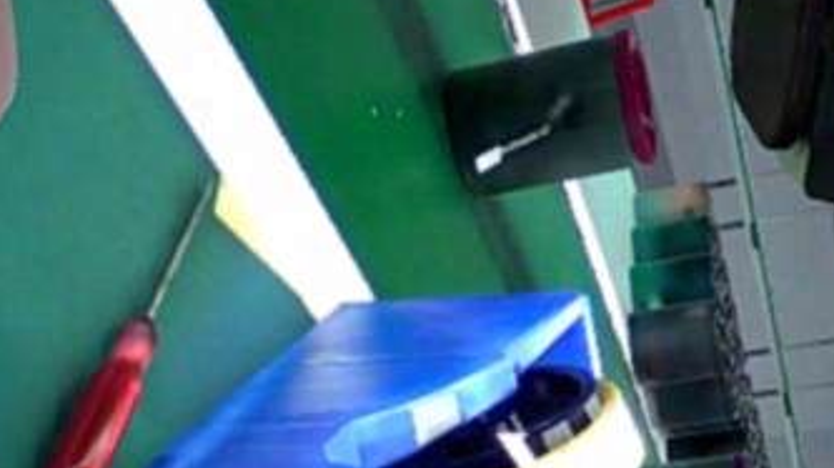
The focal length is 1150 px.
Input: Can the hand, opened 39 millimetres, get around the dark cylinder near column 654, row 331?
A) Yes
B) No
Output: B
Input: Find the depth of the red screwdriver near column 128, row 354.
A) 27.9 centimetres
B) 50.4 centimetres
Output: A
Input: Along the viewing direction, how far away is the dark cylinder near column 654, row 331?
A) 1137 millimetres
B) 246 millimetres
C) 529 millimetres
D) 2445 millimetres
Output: A
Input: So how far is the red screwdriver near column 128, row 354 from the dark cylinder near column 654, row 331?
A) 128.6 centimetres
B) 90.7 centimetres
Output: B
